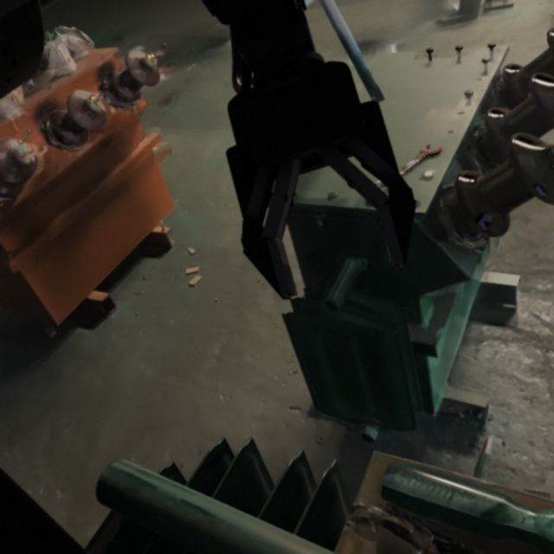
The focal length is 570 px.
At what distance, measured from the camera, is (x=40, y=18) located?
473mm

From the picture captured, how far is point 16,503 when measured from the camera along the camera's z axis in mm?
788

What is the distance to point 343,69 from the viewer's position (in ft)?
1.108

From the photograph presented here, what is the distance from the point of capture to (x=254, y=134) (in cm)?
34.4

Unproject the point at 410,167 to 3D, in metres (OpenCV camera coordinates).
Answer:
(0.259, -0.212, 1.098)

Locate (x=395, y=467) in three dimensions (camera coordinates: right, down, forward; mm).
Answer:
(83, 134, 398)

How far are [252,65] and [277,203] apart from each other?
8.7 cm

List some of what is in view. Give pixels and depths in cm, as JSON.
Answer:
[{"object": "long wrench", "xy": [423, 156], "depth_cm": 111.8}]

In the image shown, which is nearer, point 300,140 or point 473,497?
point 300,140

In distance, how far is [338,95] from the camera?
335 mm

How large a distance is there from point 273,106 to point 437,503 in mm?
277

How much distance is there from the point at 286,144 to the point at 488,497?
26.0cm

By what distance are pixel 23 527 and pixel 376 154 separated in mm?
757

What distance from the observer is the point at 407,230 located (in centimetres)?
33.9

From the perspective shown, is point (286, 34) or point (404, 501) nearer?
point (286, 34)

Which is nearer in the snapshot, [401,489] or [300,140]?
[300,140]

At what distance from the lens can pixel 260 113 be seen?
0.344 m

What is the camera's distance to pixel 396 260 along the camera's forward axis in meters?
0.339
